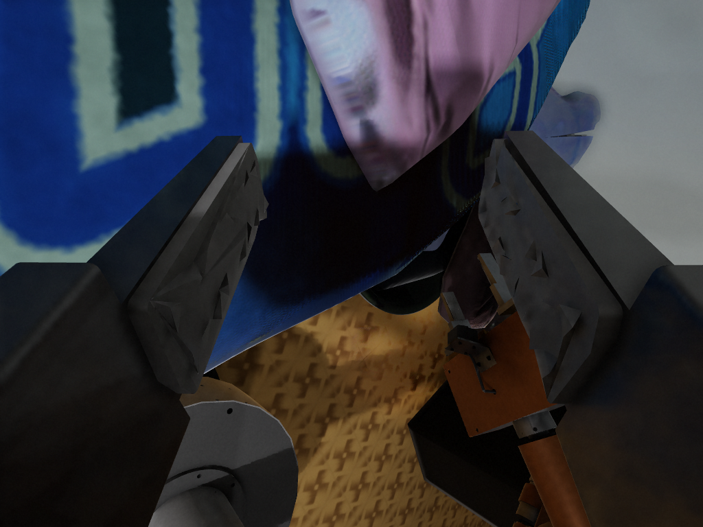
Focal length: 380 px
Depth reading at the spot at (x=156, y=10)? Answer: about 12.9cm
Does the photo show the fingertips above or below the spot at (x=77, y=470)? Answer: above
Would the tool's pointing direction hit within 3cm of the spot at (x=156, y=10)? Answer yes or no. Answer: no
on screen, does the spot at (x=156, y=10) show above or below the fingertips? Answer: above
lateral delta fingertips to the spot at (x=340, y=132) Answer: 1.5cm to the left
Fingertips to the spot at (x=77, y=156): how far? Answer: about 10.5cm
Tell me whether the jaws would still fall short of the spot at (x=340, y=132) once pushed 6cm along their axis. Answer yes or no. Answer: yes
